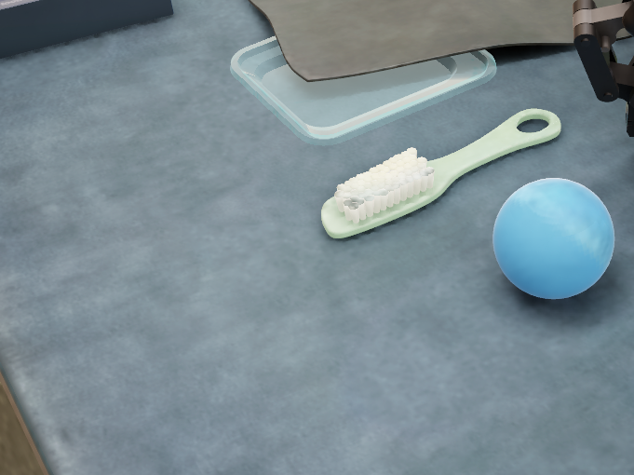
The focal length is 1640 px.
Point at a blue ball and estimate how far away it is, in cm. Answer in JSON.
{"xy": [567, 233], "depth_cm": 81.7}
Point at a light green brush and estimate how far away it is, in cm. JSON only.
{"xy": [399, 191], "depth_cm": 90.8}
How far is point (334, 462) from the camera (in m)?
0.785
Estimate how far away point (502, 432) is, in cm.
79.4
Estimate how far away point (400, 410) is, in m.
0.808
